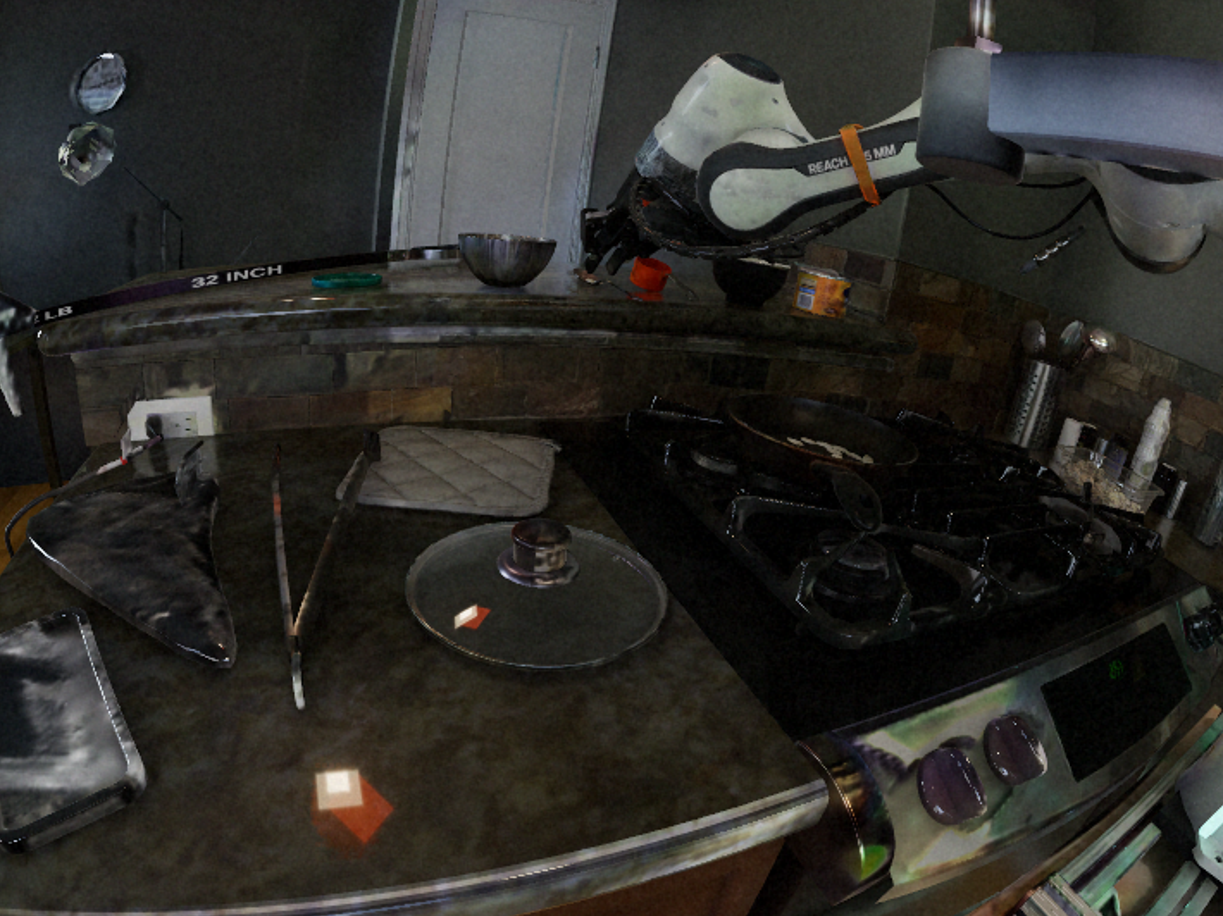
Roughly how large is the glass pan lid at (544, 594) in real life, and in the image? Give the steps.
Physical size ≈ 18.9 cm
Opposite edges: (404, 594), (668, 594)
Apparent size = 668 − 404 = 264 px
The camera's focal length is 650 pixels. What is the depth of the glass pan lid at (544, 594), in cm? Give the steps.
Depth = focal length × physical size / apparent size = 650 × 18.9 / 264 = 46.5 cm
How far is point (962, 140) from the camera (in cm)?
13.4
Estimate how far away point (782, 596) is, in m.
0.47
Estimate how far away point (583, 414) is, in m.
0.86
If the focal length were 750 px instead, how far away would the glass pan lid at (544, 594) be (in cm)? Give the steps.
Depth = focal length × physical size / apparent size = 750 × 18.9 / 264 = 53.7 cm
